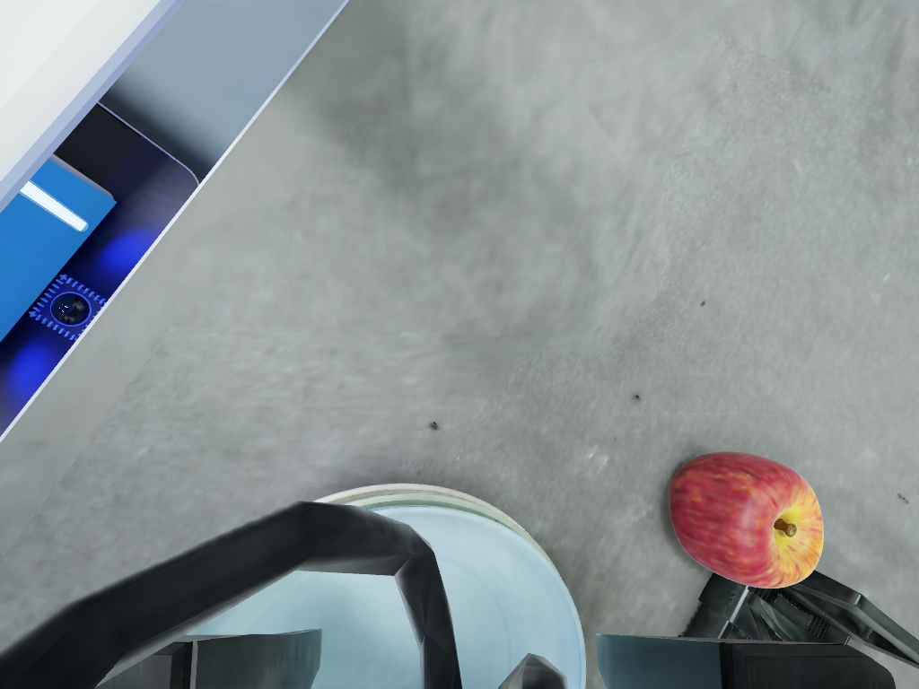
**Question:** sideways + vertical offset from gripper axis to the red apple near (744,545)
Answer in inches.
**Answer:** right: 5.5, up: 0.4

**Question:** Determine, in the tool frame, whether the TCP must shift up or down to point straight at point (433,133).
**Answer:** up

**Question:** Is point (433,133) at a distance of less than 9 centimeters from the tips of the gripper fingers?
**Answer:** no

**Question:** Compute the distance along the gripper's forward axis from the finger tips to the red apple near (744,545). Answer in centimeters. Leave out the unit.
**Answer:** 8.9

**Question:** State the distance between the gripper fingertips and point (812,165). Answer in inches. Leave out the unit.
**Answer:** 13.9

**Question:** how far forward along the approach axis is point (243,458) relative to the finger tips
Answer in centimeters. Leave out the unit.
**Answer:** 6.4

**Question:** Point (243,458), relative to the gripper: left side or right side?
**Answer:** left

